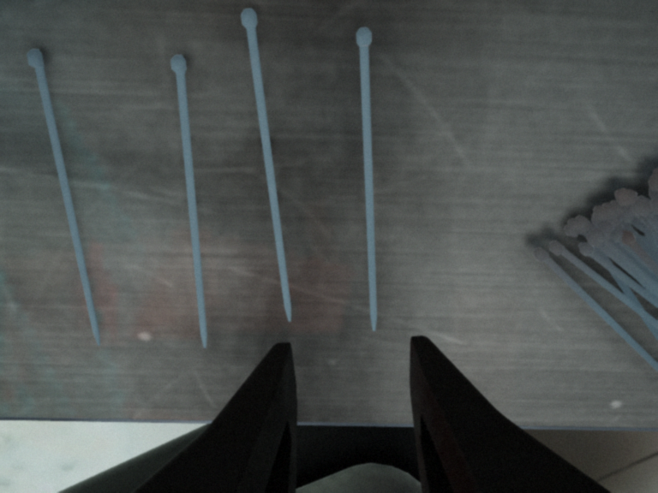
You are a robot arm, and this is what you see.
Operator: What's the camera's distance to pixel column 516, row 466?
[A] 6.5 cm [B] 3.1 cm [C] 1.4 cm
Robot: [A] 6.5 cm
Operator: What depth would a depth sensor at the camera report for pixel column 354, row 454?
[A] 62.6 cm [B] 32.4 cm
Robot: [B] 32.4 cm
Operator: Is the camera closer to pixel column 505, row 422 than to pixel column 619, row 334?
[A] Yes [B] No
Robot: [A] Yes
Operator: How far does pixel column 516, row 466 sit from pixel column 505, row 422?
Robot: 1.0 cm
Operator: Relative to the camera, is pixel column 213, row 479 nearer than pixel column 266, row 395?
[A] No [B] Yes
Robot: [B] Yes
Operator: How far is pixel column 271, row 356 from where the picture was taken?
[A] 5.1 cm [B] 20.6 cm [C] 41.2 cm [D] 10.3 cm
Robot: [D] 10.3 cm
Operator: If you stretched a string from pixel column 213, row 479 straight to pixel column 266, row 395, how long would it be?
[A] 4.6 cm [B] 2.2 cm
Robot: [B] 2.2 cm
